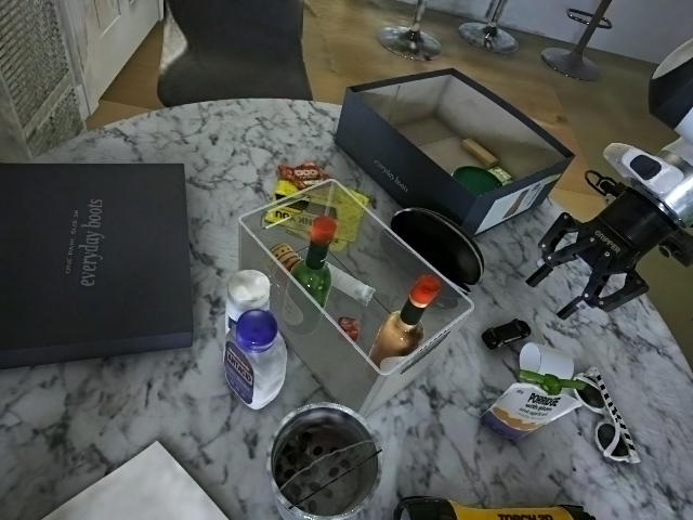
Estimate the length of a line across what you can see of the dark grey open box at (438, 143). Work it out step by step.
True size ≈ 37.9 cm
Edges: (355, 85), (531, 208)
Size in pixels = √((531 - 355)² + (208 - 85)²) = 215 px
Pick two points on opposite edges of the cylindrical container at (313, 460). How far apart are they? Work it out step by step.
True size ≈ 9.9 cm
Edges: (265, 460), (383, 460)
Size in pixels = 383 - 265 = 118 px
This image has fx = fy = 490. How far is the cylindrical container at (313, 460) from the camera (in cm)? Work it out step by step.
Distance = focal length · true size / size in pixels = 490 · 9.9 / 118 = 41.1 cm
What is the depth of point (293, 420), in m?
0.433
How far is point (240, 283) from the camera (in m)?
0.540
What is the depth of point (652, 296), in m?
1.886
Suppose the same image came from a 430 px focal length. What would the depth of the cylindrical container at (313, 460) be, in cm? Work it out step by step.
Distance = focal length · true size / size in pixels = 430 · 9.9 / 118 = 36.1 cm
